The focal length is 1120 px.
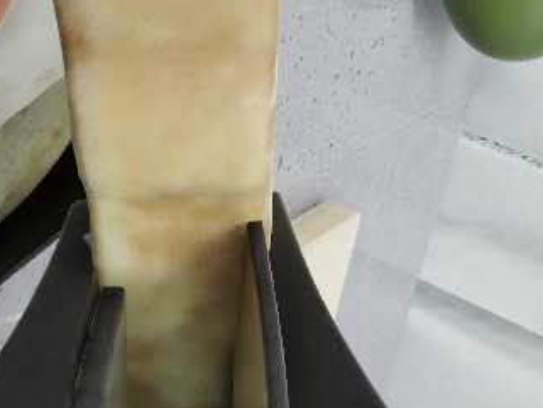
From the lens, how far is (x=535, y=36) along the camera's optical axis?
439mm

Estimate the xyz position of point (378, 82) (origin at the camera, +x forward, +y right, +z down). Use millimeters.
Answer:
(466, 44, -50)

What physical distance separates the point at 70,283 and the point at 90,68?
2.8 cm

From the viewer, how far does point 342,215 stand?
45.4cm

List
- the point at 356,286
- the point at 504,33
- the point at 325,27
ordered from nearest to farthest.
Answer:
1. the point at 325,27
2. the point at 504,33
3. the point at 356,286

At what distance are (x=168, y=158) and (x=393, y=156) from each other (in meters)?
0.42

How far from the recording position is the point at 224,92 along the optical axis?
9.6 cm

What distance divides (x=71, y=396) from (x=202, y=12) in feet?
0.12

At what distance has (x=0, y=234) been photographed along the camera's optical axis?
25.6cm

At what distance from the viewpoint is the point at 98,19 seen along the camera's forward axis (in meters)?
0.09

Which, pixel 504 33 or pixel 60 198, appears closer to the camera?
pixel 60 198

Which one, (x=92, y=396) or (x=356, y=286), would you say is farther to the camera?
(x=356, y=286)

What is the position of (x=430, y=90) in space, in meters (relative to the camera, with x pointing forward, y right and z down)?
(0.523, 0.073, -0.052)

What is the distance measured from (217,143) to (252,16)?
15 mm

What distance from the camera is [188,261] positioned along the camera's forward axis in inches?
4.51

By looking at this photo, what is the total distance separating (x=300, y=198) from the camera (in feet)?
1.47

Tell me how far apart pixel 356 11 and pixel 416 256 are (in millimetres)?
218

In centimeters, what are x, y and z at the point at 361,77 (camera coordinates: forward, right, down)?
(44.9, 3.6, -5.1)

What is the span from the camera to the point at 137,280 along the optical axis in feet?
0.38

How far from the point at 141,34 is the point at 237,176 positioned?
19mm

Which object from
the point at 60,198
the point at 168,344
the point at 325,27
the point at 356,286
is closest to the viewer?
the point at 168,344

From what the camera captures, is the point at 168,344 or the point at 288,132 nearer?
the point at 168,344

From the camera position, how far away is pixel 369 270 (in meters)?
0.55
